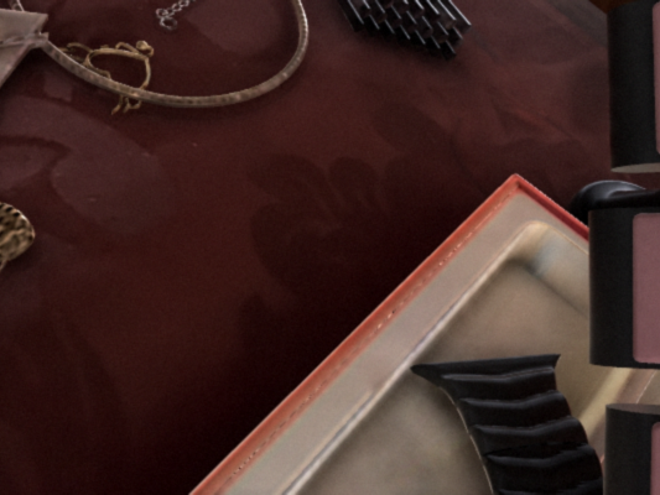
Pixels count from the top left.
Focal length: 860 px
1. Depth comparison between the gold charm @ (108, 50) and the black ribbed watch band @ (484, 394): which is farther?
The gold charm
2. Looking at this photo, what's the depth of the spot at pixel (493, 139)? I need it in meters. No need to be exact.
0.26 meters
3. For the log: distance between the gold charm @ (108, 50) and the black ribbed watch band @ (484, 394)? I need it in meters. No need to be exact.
0.13 meters
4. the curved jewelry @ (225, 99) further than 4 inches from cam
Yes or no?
Yes
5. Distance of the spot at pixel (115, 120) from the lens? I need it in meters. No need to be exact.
0.22 meters
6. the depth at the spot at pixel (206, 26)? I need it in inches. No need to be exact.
10 inches
